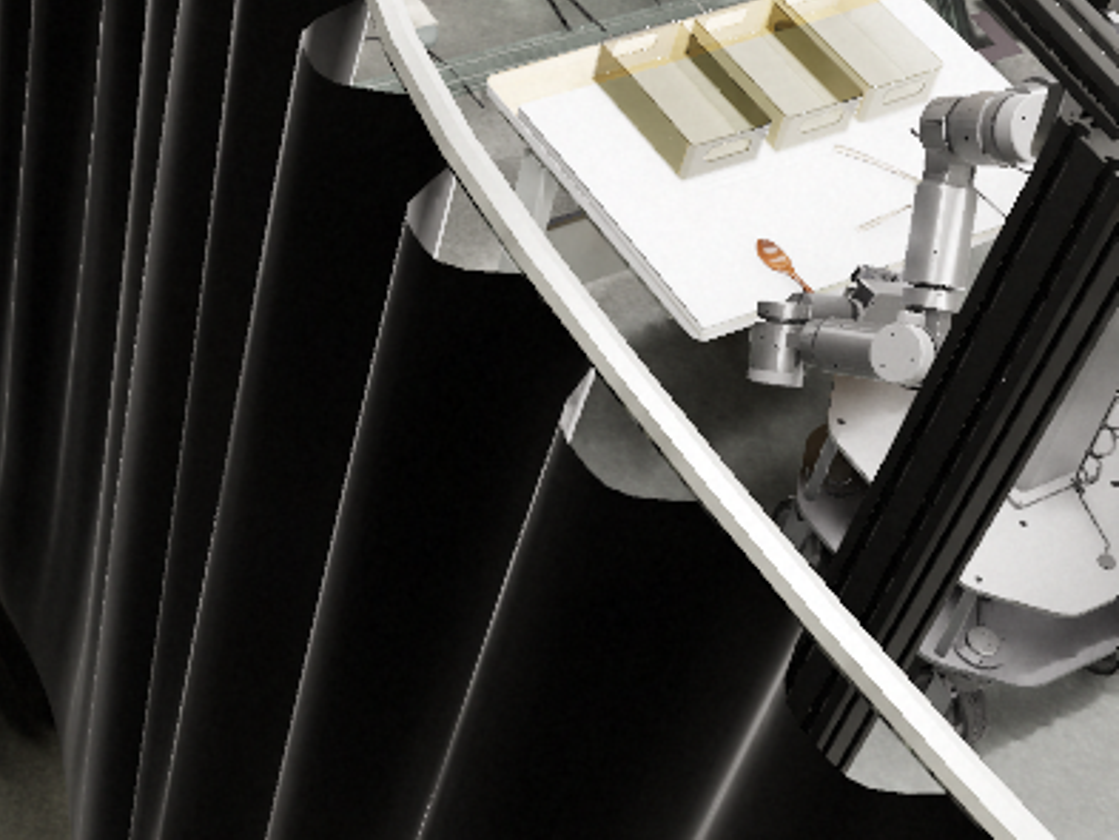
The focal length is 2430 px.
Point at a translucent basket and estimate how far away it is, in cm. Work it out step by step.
Pixel: (676, 101)
Opposite edges: (618, 34), (739, 165)
Span in the image = √((739 - 618)² + (165 - 34)²) = 178 px
Actual span ≈ 28.2 cm
Depth = focal length · actual span / span in the image = 2430 · 28.2 / 178 = 385.0 cm
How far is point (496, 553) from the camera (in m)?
1.59
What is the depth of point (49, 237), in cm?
307.3
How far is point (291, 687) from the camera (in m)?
2.00
